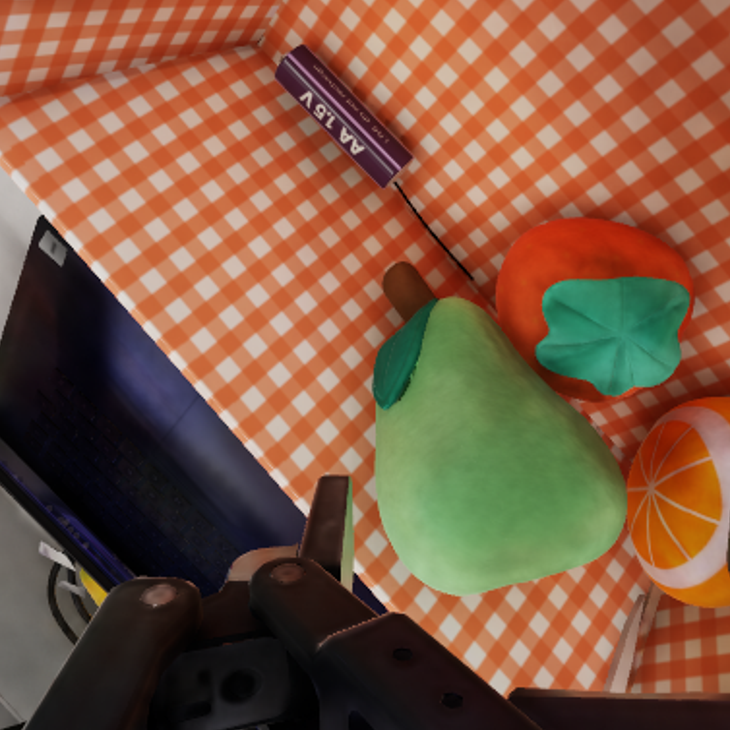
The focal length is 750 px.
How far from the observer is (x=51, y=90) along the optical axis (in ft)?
0.665

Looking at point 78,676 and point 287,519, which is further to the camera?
point 287,519

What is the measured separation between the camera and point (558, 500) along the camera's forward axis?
0.564ft

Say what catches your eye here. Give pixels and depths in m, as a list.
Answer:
- battery (330, 107): 0.224 m
- red plush (628, 283): 0.190 m
- light green plush fruit (448, 514): 0.180 m

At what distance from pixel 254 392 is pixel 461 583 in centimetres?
7.4

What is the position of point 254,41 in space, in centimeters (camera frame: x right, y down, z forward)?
(-3.6, -10.6, 24.1)

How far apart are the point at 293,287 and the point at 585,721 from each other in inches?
6.02

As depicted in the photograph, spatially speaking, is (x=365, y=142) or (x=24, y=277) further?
(x=24, y=277)

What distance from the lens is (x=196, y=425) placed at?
367 mm

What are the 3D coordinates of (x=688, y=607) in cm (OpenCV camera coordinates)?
(9.8, 7.3, 23.4)

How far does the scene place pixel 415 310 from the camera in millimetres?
216

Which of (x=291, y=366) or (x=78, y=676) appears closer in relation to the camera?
(x=78, y=676)

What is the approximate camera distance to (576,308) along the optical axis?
0.191 meters

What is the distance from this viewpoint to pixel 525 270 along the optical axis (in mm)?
203

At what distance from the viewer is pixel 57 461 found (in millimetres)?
478

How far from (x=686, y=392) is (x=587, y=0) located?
11.7cm

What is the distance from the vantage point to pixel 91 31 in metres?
0.192

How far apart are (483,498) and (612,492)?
2.9cm
